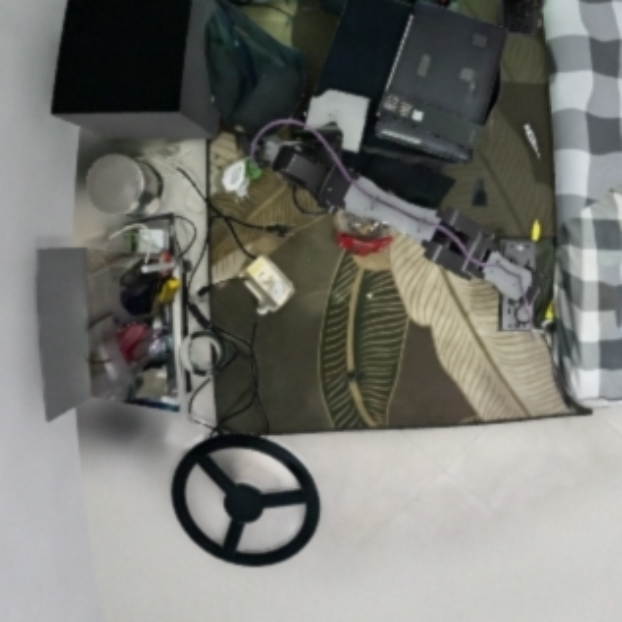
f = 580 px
Measured point to point, the white square slab at 354,114 and the black box at 130,24 are 20.8in apart.
Going straight from the dark blue-grey bag at 248,93 to the cylindrical container at 124,183 covers 14.4in.
The white square slab at 354,114 appears at a camera distance of 46.9in.
The distance between the lens and the dark blue-grey bag at 248,93 is 52.3in.
The distance separating the dark grey laptop at 424,67 and point 195,22 is roughly 20.1in.
The depth of point 195,22 is 44.2in.
The depth at point 207,48 is 47.7in.
